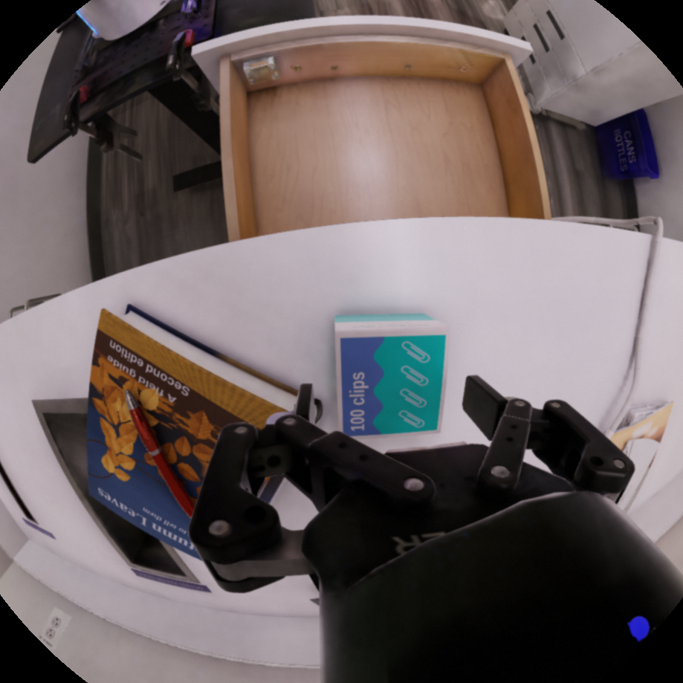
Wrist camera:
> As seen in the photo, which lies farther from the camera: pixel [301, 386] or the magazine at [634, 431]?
the magazine at [634, 431]
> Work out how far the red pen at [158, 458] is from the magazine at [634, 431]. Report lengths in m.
0.559 m
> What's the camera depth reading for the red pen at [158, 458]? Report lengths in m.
0.193 m
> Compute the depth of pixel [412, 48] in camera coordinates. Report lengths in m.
0.228 m
